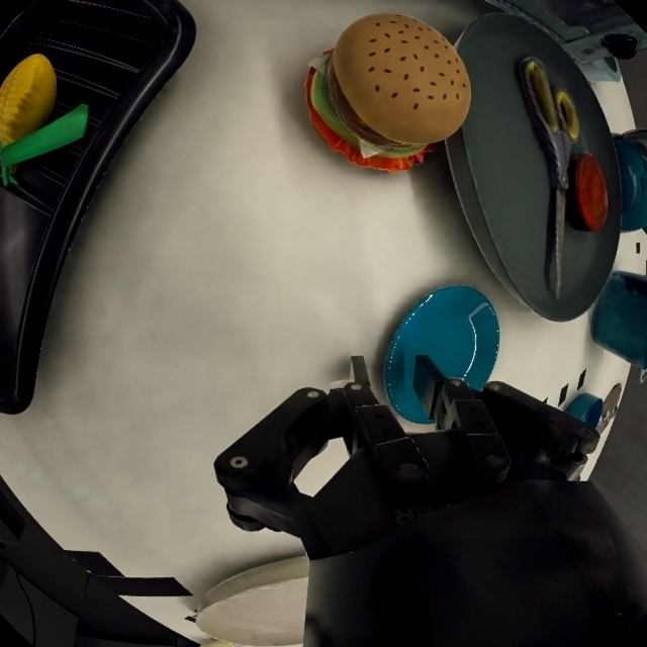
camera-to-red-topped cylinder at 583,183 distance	16.9cm
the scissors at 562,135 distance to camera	15.9cm
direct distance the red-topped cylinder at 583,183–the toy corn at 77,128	35.9cm
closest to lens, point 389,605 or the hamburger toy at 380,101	point 389,605
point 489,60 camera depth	13.9cm
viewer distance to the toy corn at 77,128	9.1cm
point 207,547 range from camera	19.0cm
